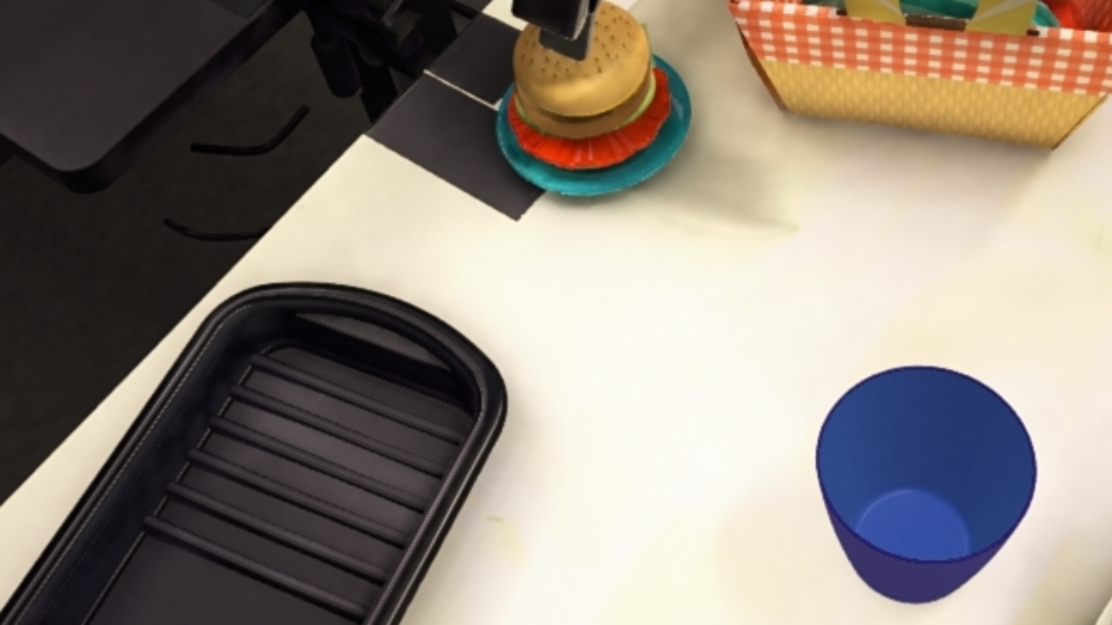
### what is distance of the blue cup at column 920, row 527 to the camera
Approx. 21.5 in.

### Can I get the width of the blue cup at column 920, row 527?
Approx. 3.1 in.

